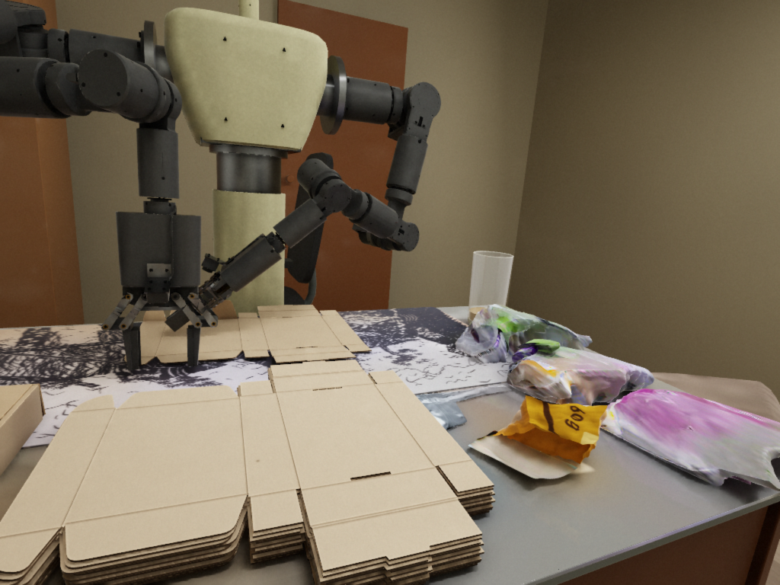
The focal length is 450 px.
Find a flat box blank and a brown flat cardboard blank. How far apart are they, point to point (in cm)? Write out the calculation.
Flat box blank: pixel (308, 445), depth ≈ 42.6 cm
Brown flat cardboard blank: pixel (327, 338), depth ≈ 79.2 cm
Difference across the image ≈ 7.2 cm
Depth difference = 79.2 - 42.6 = 36.6 cm
Total distance = √(difference across the image² + depth difference²) = √(7.2² + 36.6²) = 37.3 cm
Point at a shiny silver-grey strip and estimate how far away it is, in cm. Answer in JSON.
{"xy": [439, 404], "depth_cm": 58.6}
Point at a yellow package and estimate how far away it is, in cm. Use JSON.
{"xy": [577, 432], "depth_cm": 44.0}
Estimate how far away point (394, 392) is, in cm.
55.0
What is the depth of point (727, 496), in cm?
44.3
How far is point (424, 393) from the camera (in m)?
0.615
